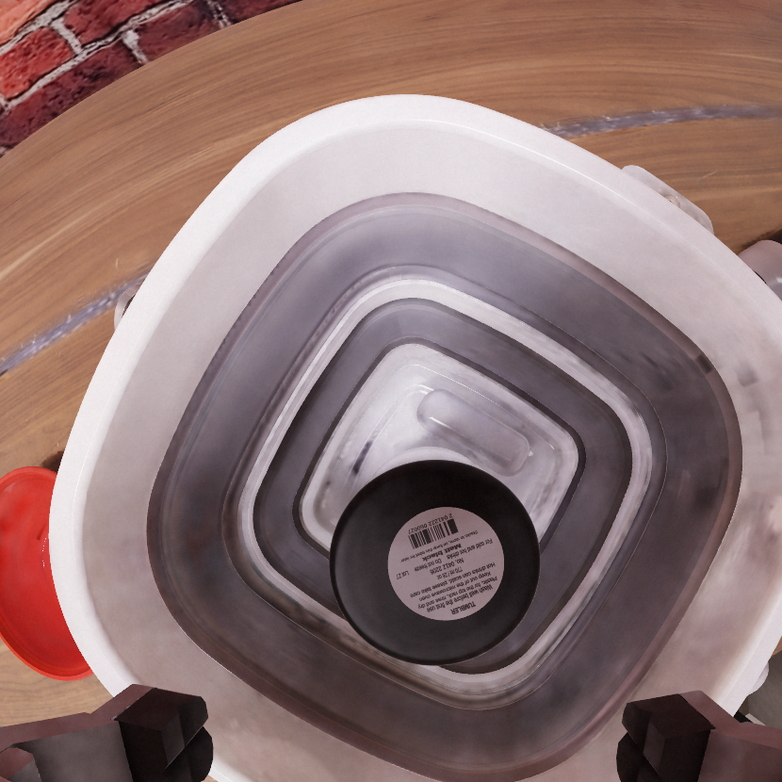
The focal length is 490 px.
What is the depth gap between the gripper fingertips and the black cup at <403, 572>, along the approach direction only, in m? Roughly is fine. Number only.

0.08

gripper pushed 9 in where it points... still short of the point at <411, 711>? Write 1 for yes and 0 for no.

0

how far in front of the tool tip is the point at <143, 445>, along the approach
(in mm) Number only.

71

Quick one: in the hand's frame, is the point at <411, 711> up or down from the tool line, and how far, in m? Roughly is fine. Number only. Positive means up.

-0.06

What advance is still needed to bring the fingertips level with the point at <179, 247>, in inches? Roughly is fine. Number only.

2

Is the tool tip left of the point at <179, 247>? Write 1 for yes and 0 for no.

0

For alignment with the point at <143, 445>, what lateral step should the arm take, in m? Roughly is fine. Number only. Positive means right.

-0.10

